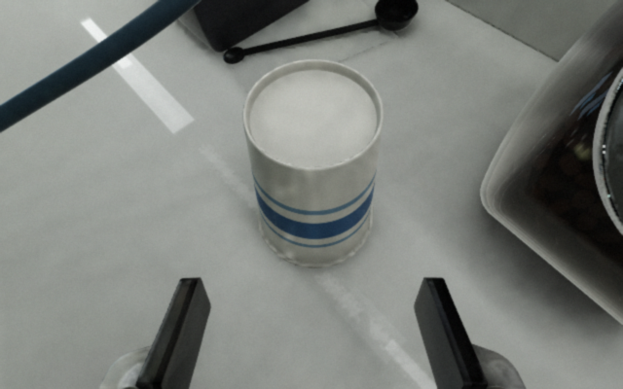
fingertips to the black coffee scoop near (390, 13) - 301 mm.
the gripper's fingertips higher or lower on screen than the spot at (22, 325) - Higher.
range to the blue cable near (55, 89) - 126 mm.
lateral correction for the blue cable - Left.
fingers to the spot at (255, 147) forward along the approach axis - 22 mm.
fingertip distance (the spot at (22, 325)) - 212 mm.
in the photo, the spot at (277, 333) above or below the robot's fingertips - Below.
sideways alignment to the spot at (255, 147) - Left: 23 mm.
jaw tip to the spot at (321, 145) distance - 52 mm.
